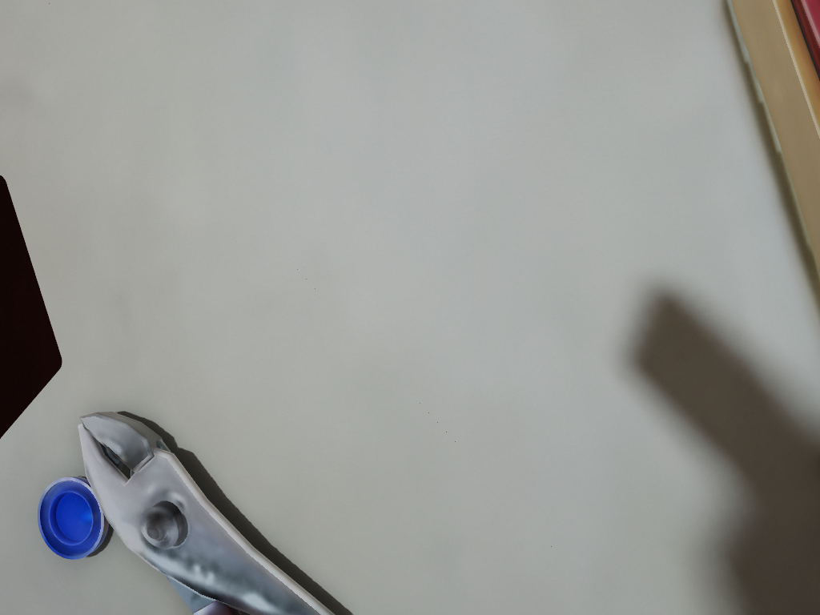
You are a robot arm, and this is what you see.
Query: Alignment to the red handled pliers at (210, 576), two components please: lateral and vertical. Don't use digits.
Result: Left by seventy-nine millimetres, down by one hundred sixty-five millimetres.
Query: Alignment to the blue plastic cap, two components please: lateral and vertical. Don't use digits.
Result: Left by one hundred thirty-nine millimetres, down by one hundred seventy-one millimetres.
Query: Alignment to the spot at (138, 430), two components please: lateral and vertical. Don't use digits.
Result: Left by one hundred eight millimetres, down by one hundred twenty-eight millimetres.
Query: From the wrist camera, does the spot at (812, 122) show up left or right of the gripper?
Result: Right.
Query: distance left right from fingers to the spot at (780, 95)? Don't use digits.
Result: Right by seventy-eight millimetres.
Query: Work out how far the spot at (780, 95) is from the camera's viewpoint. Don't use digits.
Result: One hundred eighty-four millimetres.
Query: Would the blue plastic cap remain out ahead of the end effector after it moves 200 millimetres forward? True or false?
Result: False.
